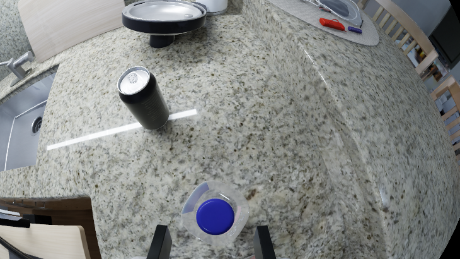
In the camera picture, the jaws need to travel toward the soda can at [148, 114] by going up.
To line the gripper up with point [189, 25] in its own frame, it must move 20.4cm up.
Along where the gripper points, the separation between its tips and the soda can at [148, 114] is 19.1cm.
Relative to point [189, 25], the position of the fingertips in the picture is lower.
